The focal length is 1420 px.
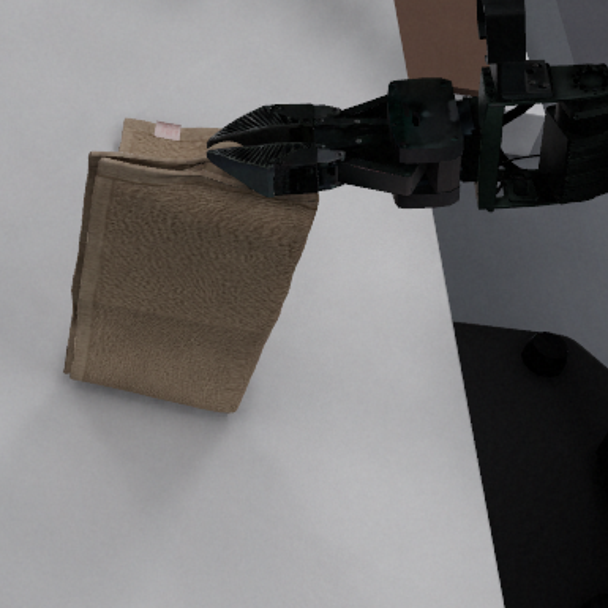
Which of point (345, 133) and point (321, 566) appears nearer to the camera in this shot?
point (345, 133)

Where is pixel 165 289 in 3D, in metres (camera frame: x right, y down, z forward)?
(-0.111, -0.011, 1.132)

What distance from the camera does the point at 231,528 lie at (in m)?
1.274

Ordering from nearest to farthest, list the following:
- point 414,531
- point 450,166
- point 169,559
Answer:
point 450,166 → point 169,559 → point 414,531

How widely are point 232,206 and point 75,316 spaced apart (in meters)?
0.242

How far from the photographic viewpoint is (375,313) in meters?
1.516

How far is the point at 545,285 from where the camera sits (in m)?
2.834

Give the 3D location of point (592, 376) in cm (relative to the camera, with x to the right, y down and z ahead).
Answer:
(44.7, 11.2, 222.3)

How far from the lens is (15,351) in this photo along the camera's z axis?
53.35 inches

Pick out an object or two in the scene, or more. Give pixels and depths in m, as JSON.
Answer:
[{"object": "brown towel", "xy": [172, 251], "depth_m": 1.081}]

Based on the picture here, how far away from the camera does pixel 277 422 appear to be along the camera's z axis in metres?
1.375

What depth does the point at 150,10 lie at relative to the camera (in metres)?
1.806

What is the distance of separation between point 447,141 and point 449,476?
50.0 centimetres

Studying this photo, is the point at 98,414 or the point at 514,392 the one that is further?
the point at 514,392

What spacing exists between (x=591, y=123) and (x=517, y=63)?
0.246ft

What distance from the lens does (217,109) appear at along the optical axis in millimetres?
1695

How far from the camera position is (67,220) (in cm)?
149.9

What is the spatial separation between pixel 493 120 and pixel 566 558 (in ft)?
3.656
